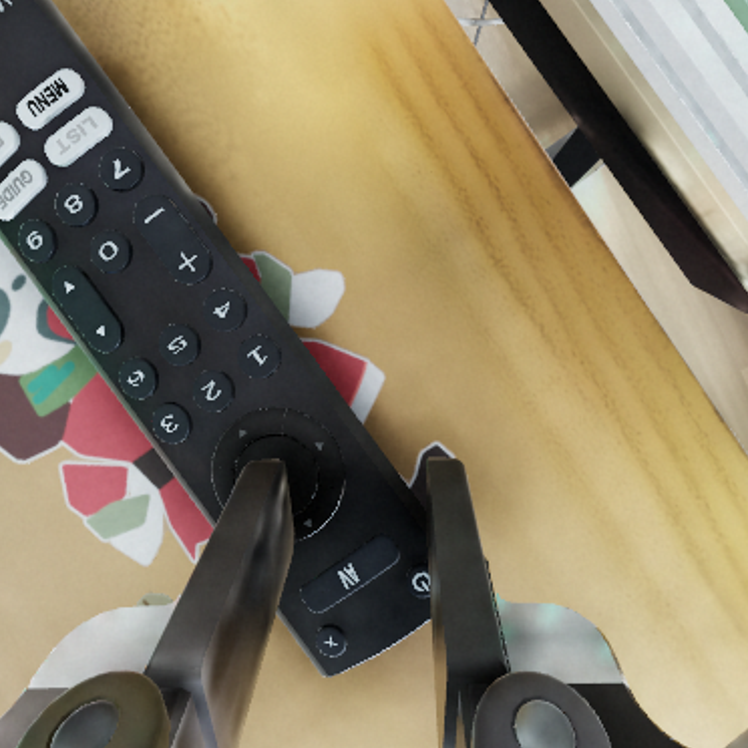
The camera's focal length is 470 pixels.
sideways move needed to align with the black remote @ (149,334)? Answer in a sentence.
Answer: The arm's lateral step to align the jaws with the black remote @ (149,334) is 4.1 cm left.
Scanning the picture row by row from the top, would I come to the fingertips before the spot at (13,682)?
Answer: Yes.
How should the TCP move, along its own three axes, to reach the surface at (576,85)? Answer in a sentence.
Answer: Using the gripper's own axes, the move from the fingertips to the surface at (576,85) is 14.9 cm right, 10.5 cm up and 36.5 cm forward.
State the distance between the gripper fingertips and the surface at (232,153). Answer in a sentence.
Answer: The gap from the gripper tips to the surface at (232,153) is around 8.2 cm.
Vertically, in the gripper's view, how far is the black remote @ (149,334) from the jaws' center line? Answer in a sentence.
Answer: In the gripper frame, the vertical correction needed to align with the black remote @ (149,334) is 2.6 cm up.
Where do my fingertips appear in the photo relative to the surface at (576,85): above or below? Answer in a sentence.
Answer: In the photo, the fingertips are below the surface at (576,85).
